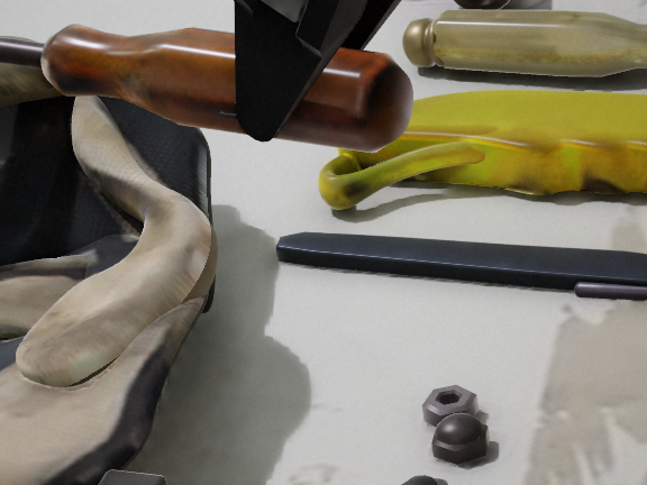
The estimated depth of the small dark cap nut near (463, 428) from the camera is 66 centimeters.
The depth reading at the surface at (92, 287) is 68 centimeters.
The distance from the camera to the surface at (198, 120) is 56 centimeters.
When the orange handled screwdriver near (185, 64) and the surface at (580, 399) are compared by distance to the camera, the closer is the orange handled screwdriver near (185, 64).
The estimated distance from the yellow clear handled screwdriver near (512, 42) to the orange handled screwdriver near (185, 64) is 26 centimeters.
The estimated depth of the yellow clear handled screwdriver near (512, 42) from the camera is 80 centimeters.
